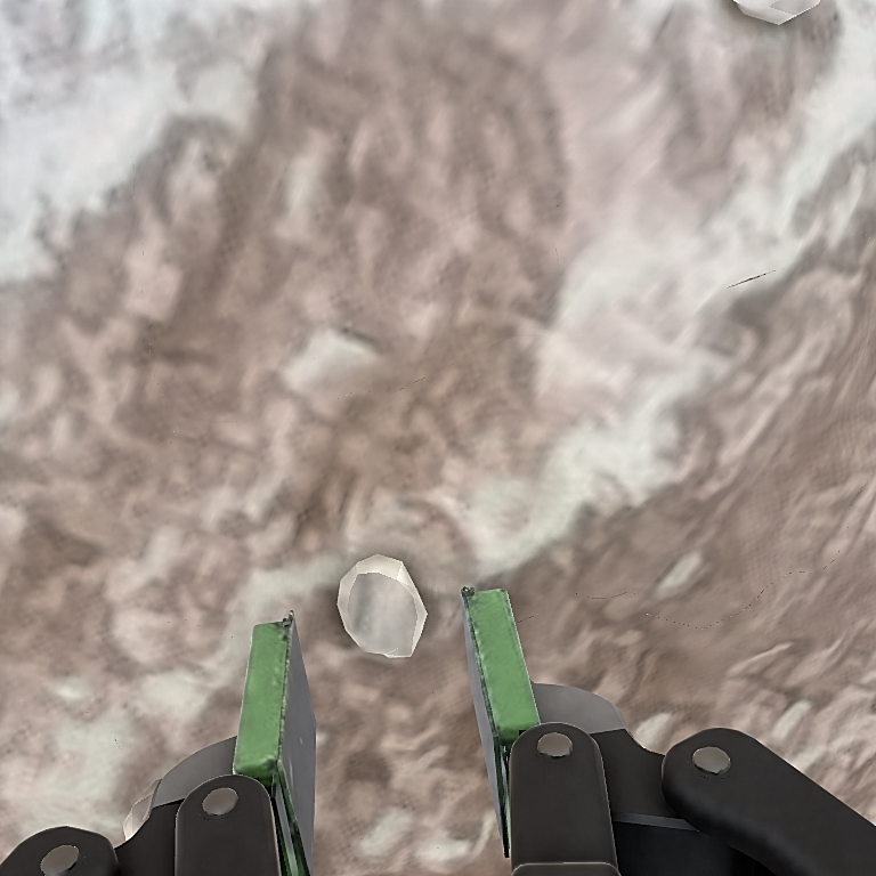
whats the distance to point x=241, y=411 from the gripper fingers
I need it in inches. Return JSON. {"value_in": 2.0}
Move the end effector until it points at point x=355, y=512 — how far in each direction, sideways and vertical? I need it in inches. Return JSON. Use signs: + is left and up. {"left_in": 0.2, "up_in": 0.6}
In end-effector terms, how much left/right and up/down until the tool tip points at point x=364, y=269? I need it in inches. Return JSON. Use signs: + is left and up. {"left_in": 0.1, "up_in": 2.6}
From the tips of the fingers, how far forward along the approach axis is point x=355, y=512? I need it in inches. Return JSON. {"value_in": 1.0}
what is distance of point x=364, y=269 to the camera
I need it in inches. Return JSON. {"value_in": 6.1}
